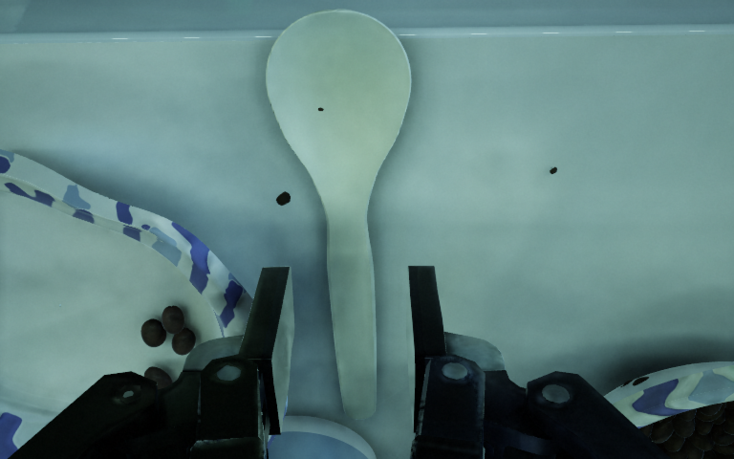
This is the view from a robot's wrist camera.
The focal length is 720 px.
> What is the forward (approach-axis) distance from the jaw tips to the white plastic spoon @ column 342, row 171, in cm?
2.9 centimeters.
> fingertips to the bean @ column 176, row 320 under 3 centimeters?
No.
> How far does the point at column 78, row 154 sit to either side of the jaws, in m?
Left 0.077 meters.
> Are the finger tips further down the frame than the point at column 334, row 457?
No.
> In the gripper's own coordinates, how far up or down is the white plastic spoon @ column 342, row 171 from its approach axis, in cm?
Up 2.3 centimeters.
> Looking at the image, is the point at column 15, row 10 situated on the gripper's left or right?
Left.
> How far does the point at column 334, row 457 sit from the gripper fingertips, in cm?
8.9 centimeters.
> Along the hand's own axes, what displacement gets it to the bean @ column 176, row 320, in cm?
Left 5.6 centimeters; down 3.2 centimeters; forward 3.4 centimeters.
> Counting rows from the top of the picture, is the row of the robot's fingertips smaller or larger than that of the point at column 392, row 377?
Smaller.
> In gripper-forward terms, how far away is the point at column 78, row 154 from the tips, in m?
0.036 meters.
